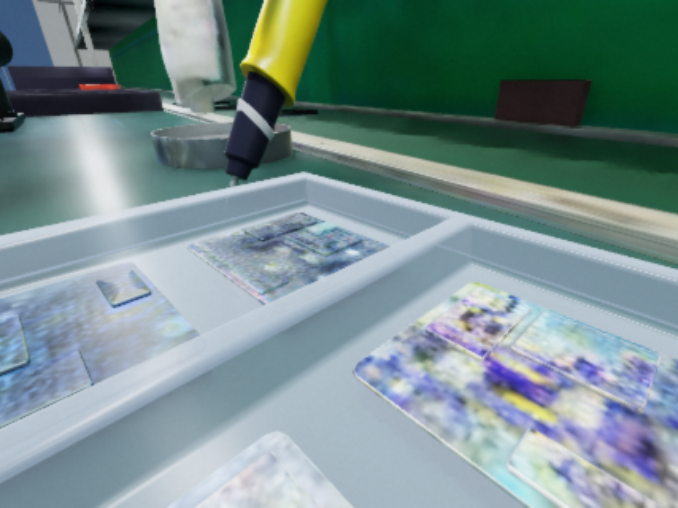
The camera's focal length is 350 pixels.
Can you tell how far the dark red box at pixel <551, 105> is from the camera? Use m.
It's 0.528m away.
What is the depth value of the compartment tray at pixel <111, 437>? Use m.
Close to 0.058m.
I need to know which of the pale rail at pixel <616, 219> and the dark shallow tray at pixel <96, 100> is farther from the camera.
The dark shallow tray, I'd say.
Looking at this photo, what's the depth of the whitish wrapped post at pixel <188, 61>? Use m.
That's 0.694m.
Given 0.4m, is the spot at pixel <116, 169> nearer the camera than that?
yes
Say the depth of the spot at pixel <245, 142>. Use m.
0.208m.
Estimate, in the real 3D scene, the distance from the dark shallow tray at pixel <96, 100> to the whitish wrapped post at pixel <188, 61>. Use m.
~0.295m
